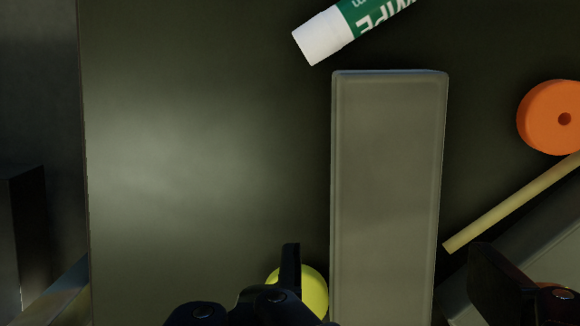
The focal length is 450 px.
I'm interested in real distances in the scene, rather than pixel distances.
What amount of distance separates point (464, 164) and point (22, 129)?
39.95 inches

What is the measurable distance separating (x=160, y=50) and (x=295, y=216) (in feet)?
0.34

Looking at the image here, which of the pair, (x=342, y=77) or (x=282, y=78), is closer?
(x=342, y=77)

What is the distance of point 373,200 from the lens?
0.19 metres

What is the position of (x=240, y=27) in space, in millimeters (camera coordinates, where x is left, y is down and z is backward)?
(23, -62, -205)

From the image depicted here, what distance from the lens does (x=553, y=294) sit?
0.12m

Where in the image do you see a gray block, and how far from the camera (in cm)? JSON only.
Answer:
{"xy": [381, 128], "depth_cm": 18.7}

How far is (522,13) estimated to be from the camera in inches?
7.85

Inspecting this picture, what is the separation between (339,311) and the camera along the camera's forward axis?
0.21m

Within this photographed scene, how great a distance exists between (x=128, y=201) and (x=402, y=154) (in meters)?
0.14

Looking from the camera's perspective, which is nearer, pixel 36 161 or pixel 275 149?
pixel 275 149

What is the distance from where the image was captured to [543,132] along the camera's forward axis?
20.1cm

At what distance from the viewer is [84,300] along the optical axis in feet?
2.61

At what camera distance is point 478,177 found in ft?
0.72

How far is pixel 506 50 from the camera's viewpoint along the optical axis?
0.20 meters

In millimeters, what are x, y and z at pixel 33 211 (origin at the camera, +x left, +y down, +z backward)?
(495, 94, -863)

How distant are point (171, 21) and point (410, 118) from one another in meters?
0.12

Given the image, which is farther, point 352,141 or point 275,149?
point 275,149

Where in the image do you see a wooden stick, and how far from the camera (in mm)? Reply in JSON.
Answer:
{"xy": [460, 239], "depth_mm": 220}
